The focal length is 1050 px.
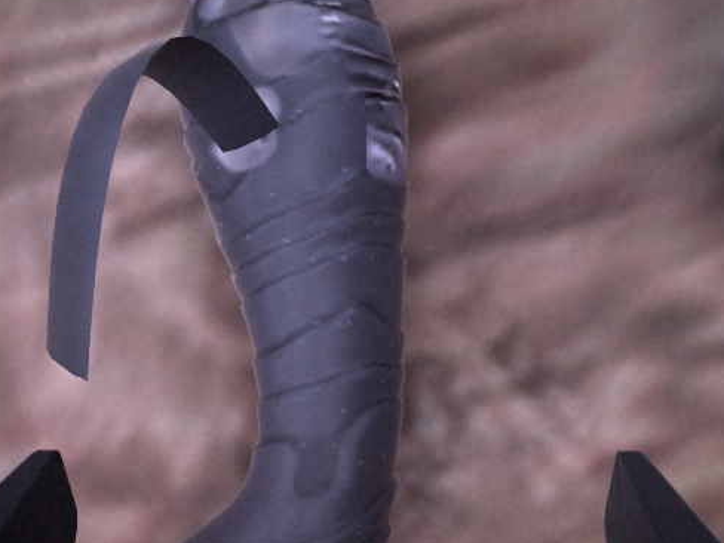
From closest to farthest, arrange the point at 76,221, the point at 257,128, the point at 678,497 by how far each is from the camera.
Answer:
the point at 678,497 < the point at 76,221 < the point at 257,128

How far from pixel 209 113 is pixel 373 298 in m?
0.045

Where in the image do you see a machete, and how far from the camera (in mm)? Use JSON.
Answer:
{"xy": [321, 186], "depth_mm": 190}

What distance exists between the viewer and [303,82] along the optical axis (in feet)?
0.620

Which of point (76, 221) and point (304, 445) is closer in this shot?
point (76, 221)

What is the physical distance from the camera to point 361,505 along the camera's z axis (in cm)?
19.3

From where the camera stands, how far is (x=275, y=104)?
0.619 feet

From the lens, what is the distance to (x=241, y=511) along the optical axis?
0.197m

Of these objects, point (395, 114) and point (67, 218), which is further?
point (395, 114)

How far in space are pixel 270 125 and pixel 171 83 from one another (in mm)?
22

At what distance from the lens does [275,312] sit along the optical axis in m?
0.194

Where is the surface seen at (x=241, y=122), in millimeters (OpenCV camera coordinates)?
(-21, -26, 183)

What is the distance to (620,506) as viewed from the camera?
12.9 centimetres

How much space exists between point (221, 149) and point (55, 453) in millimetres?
74

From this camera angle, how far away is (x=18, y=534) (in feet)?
0.387

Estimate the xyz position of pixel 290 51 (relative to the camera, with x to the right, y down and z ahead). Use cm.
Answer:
(-1.3, -4.0, 19.0)

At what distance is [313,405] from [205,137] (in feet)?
0.177

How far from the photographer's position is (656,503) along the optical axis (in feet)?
0.383
